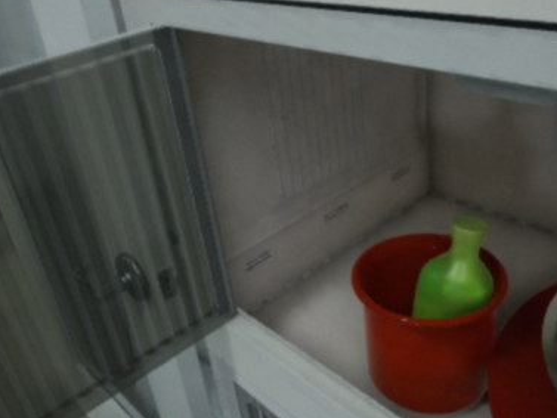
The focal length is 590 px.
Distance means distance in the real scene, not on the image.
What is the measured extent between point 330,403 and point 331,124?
23.0cm

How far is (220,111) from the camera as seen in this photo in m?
0.399

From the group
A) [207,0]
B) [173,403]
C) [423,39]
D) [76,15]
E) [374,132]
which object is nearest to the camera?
[423,39]

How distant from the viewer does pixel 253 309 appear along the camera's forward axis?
0.471 metres

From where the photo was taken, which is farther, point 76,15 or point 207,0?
point 76,15

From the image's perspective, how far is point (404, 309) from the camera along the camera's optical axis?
41.4 cm

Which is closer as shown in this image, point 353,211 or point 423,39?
point 423,39

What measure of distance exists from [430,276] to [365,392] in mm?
98

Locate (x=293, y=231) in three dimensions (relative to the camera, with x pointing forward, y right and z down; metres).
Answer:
(0.477, 0.012, 0.018)

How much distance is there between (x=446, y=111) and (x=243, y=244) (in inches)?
9.39

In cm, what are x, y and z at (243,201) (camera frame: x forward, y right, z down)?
(43.8, -2.6, -0.6)

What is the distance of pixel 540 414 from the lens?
332 millimetres

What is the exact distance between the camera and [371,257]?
0.383 meters

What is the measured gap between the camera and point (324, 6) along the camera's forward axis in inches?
8.33

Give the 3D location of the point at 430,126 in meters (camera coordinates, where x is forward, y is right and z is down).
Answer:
(0.565, 0.147, -0.080)

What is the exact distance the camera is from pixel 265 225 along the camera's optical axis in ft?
1.508

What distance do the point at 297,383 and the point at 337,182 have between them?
198 mm

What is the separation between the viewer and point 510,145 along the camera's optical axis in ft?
1.669

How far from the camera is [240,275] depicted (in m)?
0.451

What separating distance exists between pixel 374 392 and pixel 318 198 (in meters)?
0.169

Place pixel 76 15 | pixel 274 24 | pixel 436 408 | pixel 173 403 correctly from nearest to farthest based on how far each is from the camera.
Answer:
pixel 274 24 → pixel 436 408 → pixel 76 15 → pixel 173 403

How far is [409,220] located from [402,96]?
0.384ft

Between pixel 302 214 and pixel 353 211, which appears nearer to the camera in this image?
pixel 302 214
